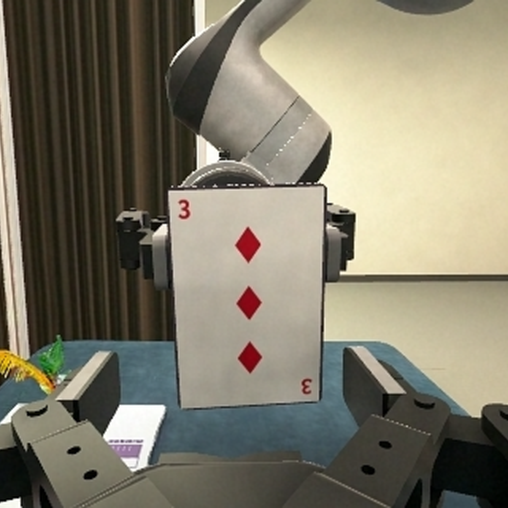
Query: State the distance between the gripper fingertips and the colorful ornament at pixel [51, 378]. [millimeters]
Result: 439 mm
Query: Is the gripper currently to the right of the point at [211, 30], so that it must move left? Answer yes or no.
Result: Yes
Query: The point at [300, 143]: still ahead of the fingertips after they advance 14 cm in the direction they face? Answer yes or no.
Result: Yes
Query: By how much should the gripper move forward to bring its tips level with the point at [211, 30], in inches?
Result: 8.6 in
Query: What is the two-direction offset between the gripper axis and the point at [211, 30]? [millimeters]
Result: Left: 17 mm, up: 214 mm
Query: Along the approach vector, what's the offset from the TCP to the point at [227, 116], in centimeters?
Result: 22.1 cm
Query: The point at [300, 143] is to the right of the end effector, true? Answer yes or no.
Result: Yes
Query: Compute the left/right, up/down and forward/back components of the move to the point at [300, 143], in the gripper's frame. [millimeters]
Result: Right: 65 mm, up: 117 mm, forward: 222 mm
